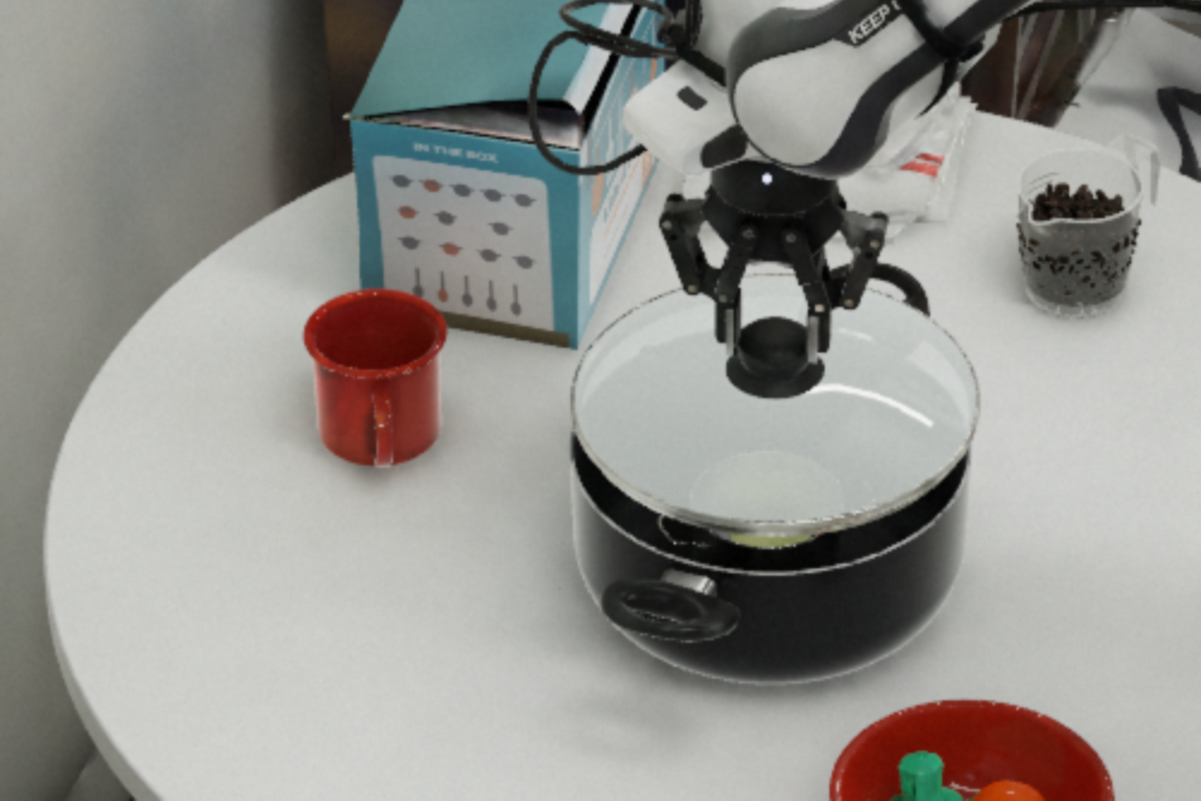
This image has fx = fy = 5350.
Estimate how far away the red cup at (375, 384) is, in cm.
356.7
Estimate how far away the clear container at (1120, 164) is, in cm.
355.6
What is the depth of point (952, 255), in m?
3.564
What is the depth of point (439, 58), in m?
3.451
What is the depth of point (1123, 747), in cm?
317.0
